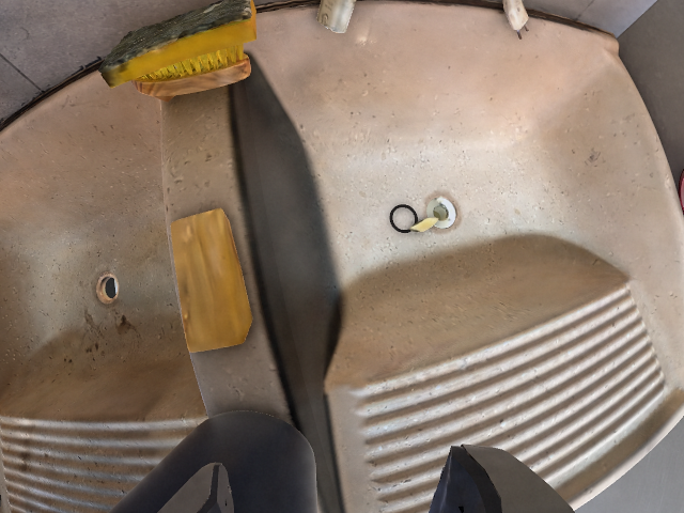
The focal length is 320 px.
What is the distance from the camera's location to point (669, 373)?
281 mm

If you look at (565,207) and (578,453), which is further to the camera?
(565,207)

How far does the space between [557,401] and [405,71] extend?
456mm

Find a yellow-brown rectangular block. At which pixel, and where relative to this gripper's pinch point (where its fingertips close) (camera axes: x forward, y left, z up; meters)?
[220, 276], offset (0.134, 0.080, 0.050)

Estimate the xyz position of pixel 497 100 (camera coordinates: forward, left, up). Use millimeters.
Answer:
(437, -259, 259)

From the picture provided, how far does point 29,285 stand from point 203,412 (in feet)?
1.69

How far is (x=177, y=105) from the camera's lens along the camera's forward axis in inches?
9.57

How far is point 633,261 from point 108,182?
853mm

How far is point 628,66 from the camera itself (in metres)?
0.30

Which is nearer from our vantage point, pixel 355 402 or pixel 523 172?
pixel 355 402

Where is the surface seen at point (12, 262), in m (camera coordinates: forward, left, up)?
(0.392, 0.674, -0.012)

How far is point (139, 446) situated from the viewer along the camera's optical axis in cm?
27.9

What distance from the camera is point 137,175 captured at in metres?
0.41

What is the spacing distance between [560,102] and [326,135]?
42.3cm

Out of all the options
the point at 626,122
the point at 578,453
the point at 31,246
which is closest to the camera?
the point at 578,453

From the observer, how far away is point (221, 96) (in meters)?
0.25

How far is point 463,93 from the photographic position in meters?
0.41

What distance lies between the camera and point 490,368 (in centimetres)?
32.2
